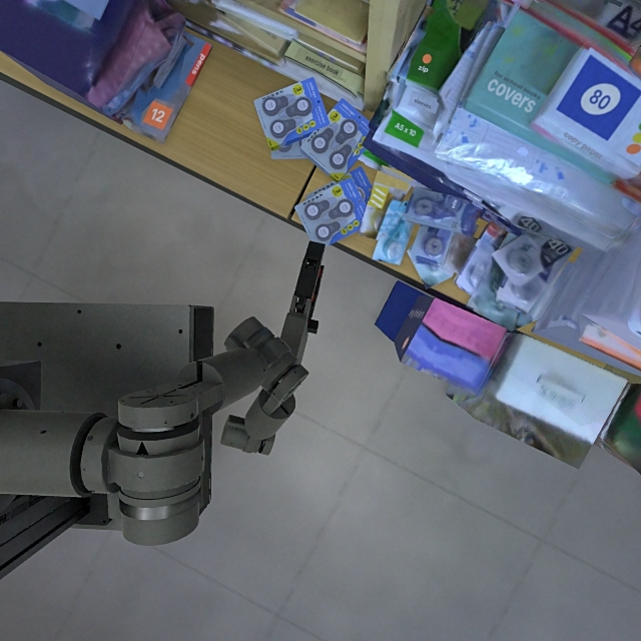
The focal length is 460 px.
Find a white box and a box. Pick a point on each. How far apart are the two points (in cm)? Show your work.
White box: pixel (539, 407), depth ≈ 107.4 cm
Box: pixel (436, 324), depth ≈ 112.7 cm
Difference across the image ≈ 29.7 cm
Depth difference = 112.7 − 107.4 = 5.3 cm
Distance = √(difference across the image² + depth difference²) = √(29.7² + 5.3²) = 30.2 cm
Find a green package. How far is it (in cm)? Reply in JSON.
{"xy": [432, 65], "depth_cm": 94.5}
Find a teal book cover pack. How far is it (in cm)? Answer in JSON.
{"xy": [498, 97], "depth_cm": 90.1}
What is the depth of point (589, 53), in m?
0.820
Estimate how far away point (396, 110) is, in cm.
100.0
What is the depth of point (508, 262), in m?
1.116
